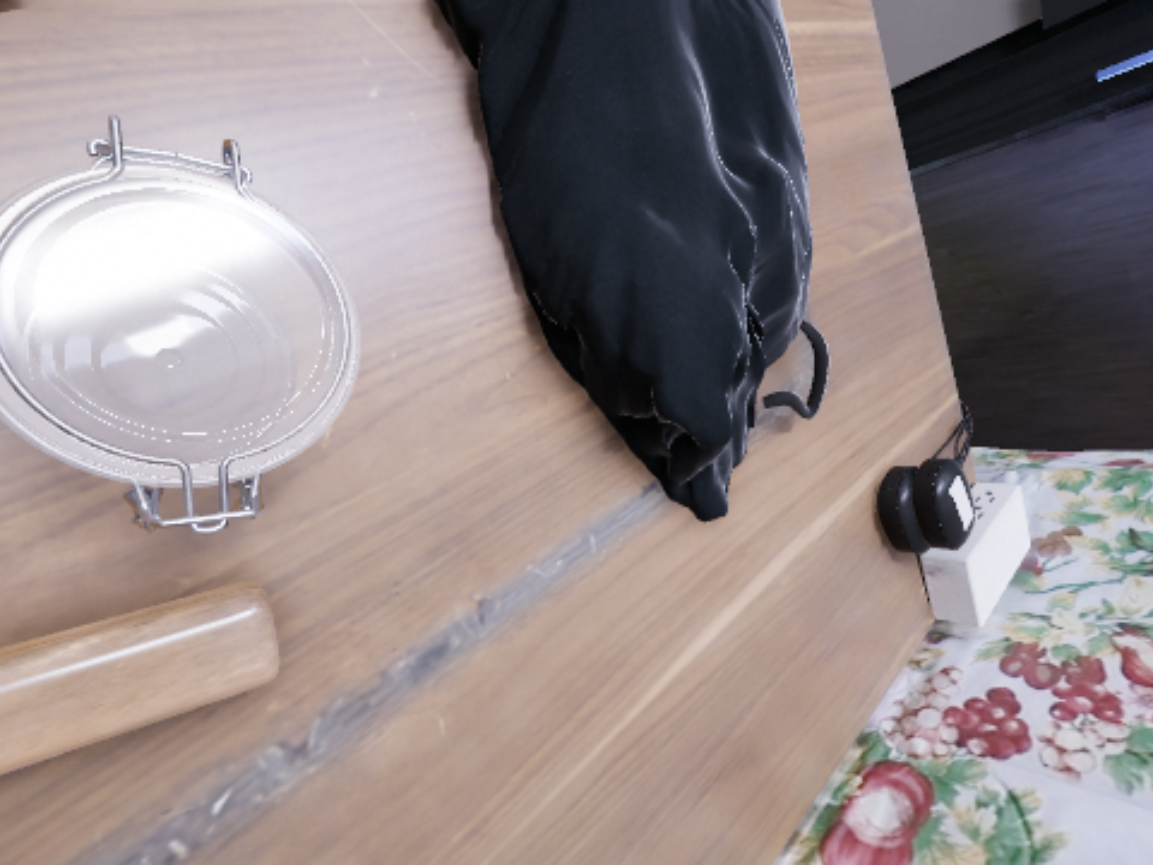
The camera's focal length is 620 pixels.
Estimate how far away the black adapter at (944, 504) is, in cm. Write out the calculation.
Real size ≈ 7.2 cm
Opposite edges: (944, 459), (944, 550)
Apparent size = 550 − 459 = 91 px
Depth = focal length × real size / apparent size = 620 × 7.2 / 91 = 49.1 cm
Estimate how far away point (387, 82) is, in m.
0.263
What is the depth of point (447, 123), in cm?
28.0
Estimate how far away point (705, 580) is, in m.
0.380
